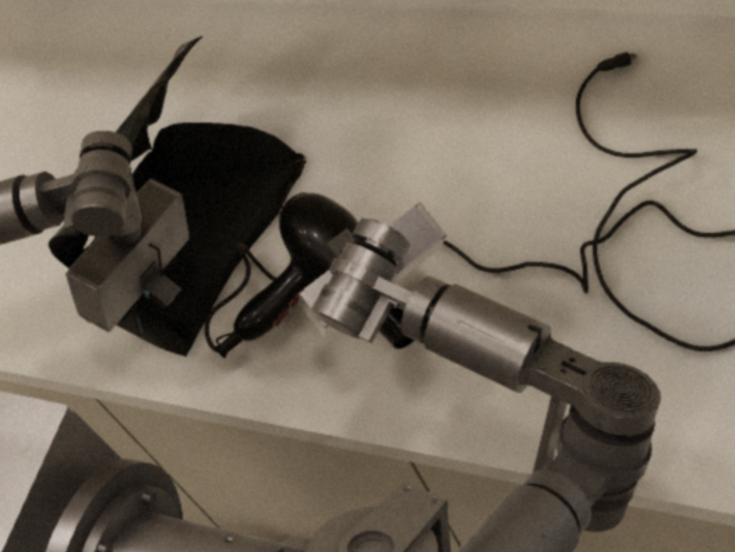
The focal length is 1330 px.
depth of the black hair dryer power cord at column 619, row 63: 1.62 meters
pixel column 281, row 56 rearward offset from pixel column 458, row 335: 0.70 meters
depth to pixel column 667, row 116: 1.58 meters
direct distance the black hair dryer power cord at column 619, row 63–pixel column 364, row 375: 0.50 meters
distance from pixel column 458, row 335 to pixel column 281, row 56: 0.80 meters
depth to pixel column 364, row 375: 1.50 meters
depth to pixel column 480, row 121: 1.65 meters
